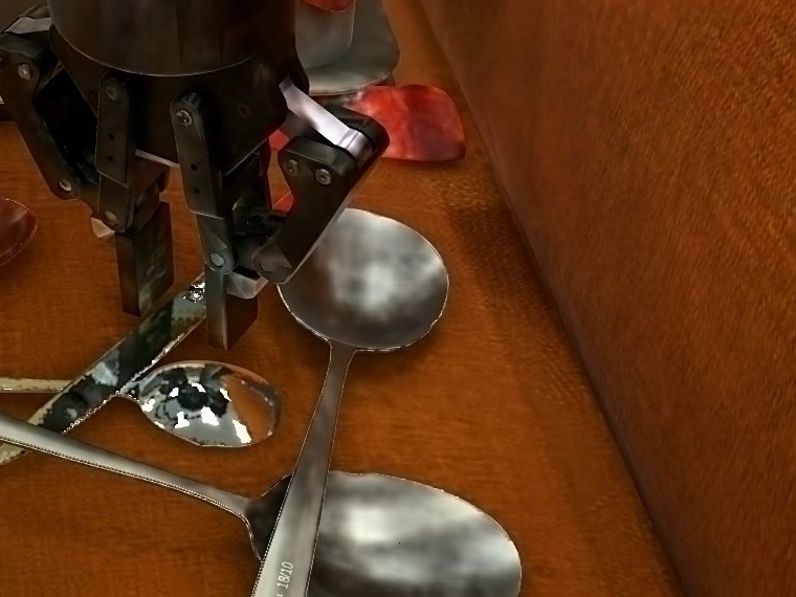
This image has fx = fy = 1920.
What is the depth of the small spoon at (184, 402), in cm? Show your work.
Real span ≈ 4.9 cm
Edges: (131, 400), (281, 407)
Span in the image = √((281 − 131)² + (407 − 400)²) = 150 px
Depth = focal length × real span ÷ span in the image = 1920 × 4.9 ÷ 150 = 62.7 cm
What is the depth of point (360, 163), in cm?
56.7
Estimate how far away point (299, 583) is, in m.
0.533
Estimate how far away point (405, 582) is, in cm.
55.9
